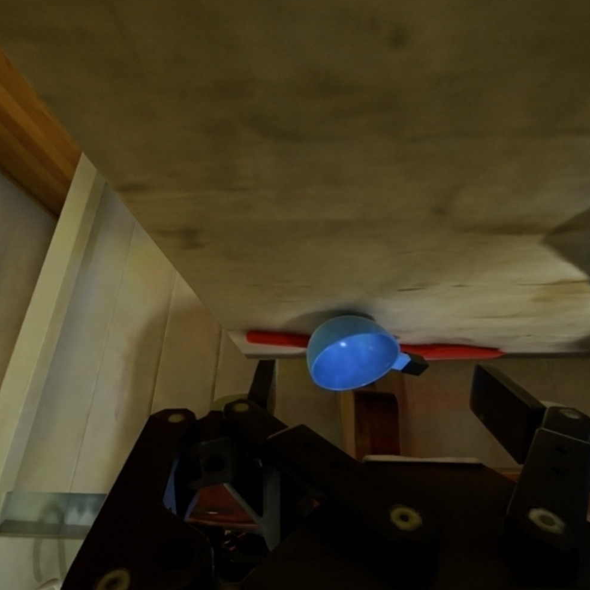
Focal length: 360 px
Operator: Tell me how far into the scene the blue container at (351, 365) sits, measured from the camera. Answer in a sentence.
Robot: The blue container at (351, 365) sits about 30.7 centimetres away.
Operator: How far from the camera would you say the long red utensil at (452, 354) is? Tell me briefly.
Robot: Close to 36.4 centimetres.
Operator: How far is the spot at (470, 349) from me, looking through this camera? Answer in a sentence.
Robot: I'd estimate 35.5 centimetres.
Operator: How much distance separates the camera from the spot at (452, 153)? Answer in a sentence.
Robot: I'd estimate 13.2 centimetres.
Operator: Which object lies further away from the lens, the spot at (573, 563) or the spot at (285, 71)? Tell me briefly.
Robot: The spot at (285, 71).
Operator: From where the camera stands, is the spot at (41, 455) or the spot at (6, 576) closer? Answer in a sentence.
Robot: It looks like the spot at (6, 576) is nearer.
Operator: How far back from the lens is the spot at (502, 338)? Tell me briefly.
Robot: Maybe 34.0 centimetres.
